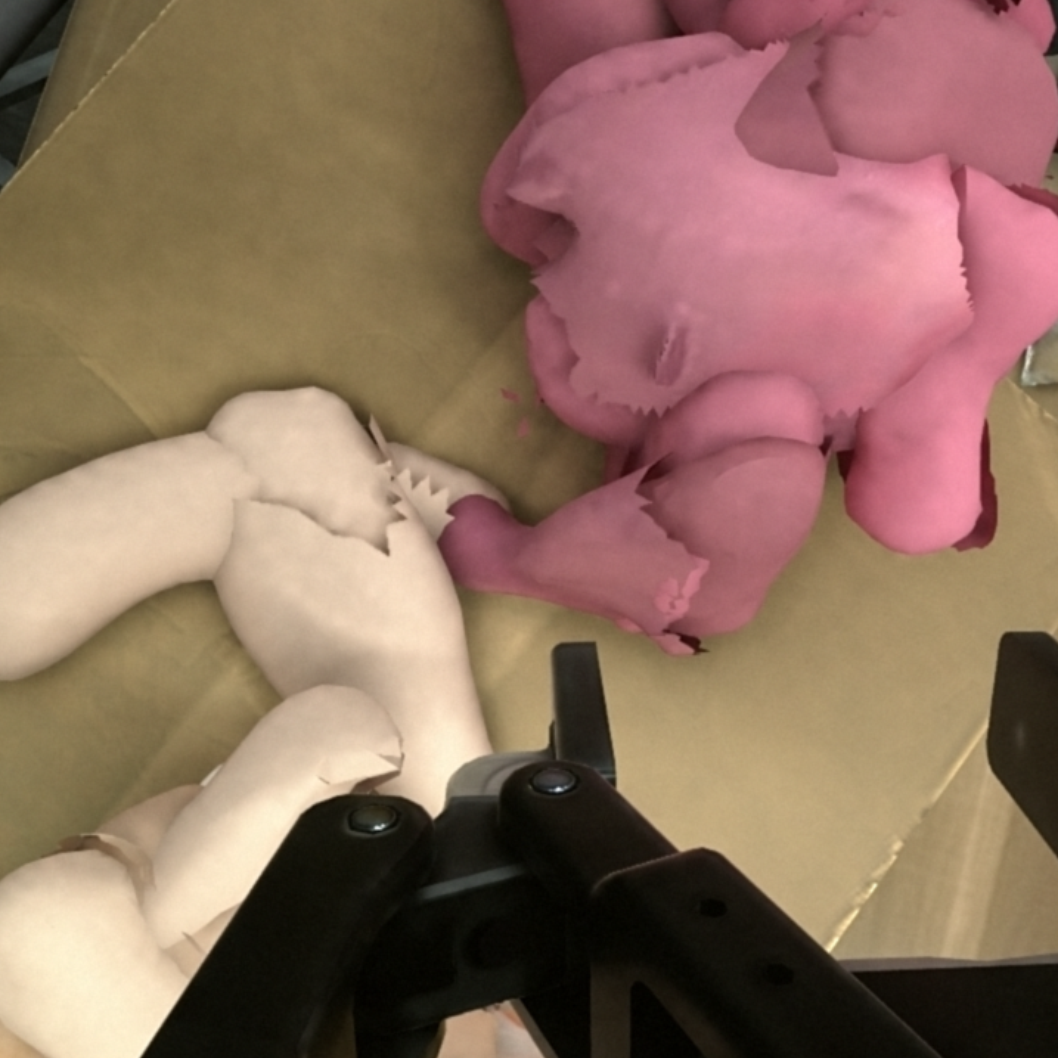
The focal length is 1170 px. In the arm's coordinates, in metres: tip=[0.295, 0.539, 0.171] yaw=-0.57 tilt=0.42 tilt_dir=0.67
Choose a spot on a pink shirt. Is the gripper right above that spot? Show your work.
Pink shirt: at (692, 132)
Where the gripper would land: (572, 655)
Offset right in the picture ≈ 0.017 m
Offset up in the picture ≈ 0.126 m
Picture right, in the arm's axes = (cos(yaw), sin(yaw)) = (cos(-0.57), sin(-0.57)) = (0.842, -0.540)
Picture up, in the arm's axes = (-sin(yaw), cos(yaw)) = (0.540, 0.842)
Move = offset right · picture right + offset up · picture up = 0.017 · (0.842, -0.540) + 0.126 · (0.540, 0.842) = (0.082, 0.097) m
Goal = tip + move = (0.295, 0.539) + (0.082, 0.097) = (0.377, 0.636) m
Length of the move = √(0.082² + 0.097²) = 0.127 m
Lined up (within 0.02 m)? 0.127 ≥ 0.02, so no
